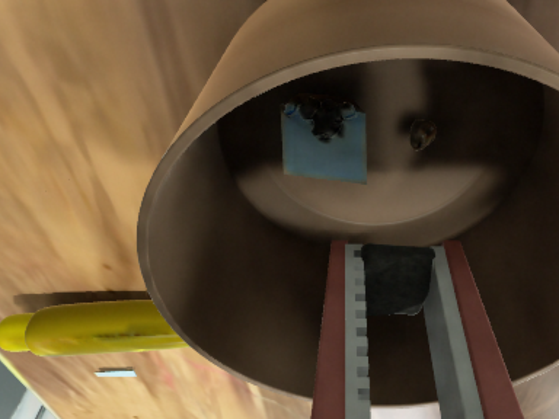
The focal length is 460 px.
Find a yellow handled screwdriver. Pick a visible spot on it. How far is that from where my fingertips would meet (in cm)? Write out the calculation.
Where the fingertips would meet: pixel (393, 271), depth ≈ 10.9 cm
Yellow handled screwdriver: pixel (134, 320), depth ≈ 17.8 cm
Ahead = object depth - fingertip depth = 17.8 - 10.9 = 6.9 cm
Right of the fingertips ≈ -9.2 cm
Down from the fingertips ≈ 2.8 cm
Distance = √(ahead² + right² + down²) = √(6.9² + (-9.2)² + 2.8²) = 11.8 cm
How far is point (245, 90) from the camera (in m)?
0.063
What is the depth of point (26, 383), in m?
0.237
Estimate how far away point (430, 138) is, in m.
0.128
